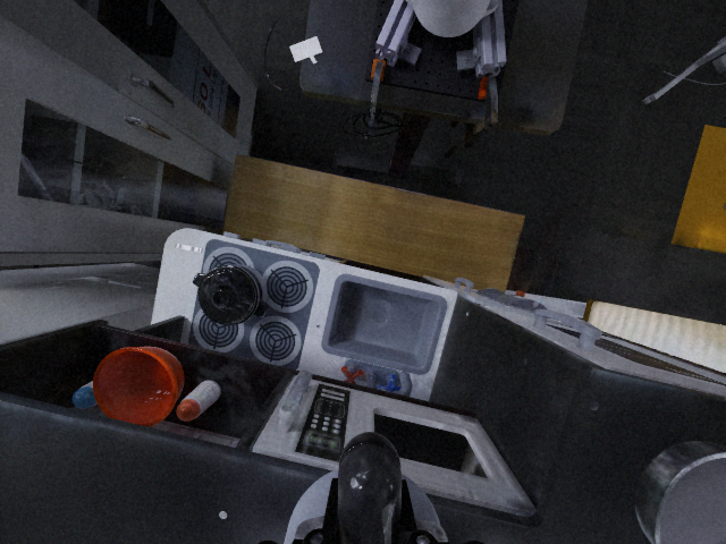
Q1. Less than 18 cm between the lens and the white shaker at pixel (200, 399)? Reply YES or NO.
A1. NO

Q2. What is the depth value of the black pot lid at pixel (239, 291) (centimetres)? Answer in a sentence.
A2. From where the picture was taken, the black pot lid at pixel (239, 291) is about 52 cm away.

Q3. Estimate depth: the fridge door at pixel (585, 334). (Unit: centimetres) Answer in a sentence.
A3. In camera coordinates, the fridge door at pixel (585, 334) has a depth of 29 cm.

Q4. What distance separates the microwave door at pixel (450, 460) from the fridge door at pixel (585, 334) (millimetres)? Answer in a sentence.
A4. The microwave door at pixel (450, 460) and the fridge door at pixel (585, 334) sit about 205 mm from each other.

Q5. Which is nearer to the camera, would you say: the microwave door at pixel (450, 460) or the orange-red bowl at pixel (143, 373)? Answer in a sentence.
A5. Looking at the microwave door at pixel (450, 460) and the orange-red bowl at pixel (143, 373), the camera sits closer to the microwave door.

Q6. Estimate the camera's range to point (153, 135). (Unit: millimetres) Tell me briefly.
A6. Point (153, 135) appears at a camera distance of 827 mm.

